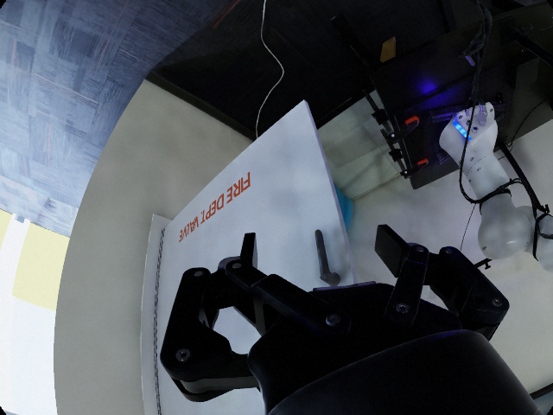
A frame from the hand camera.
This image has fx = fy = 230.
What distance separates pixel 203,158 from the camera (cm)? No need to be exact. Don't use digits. one hundred ten centimetres
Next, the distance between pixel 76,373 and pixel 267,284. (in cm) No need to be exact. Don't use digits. seventy-three centimetres
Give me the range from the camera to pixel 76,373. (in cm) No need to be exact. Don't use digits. thirty-five centimetres
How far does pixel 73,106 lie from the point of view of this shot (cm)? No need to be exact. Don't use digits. one hundred seven centimetres
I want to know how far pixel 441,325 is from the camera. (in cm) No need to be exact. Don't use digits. six centimetres
